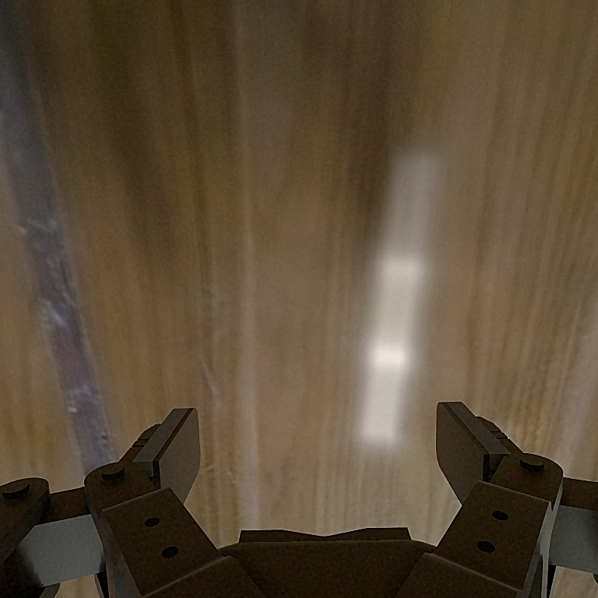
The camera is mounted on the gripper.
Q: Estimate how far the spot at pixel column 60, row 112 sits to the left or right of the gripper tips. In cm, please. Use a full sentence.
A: The sideways correction needed to align the end effector with the spot at pixel column 60, row 112 is 10.3 centimetres to the left.
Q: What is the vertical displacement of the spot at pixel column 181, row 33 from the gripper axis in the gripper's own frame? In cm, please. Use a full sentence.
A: In the gripper's frame, the spot at pixel column 181, row 33 sits relative to its pointing line, up or down, at 14.0 centimetres up.
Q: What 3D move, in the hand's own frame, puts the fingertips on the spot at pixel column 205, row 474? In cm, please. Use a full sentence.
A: Go 6.1 centimetres to the left, 7.0 centimetres down and 9.2 centimetres forward.
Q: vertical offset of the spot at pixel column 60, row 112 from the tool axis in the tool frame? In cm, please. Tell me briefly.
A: It's 11.4 centimetres up.
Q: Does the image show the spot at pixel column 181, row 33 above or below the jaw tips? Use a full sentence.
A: In the image, the spot at pixel column 181, row 33 is above the jaw tips.
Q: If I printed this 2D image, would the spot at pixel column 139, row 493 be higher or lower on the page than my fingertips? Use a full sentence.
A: In the 2D image, the spot at pixel column 139, row 493 appears lower than the fingertips.
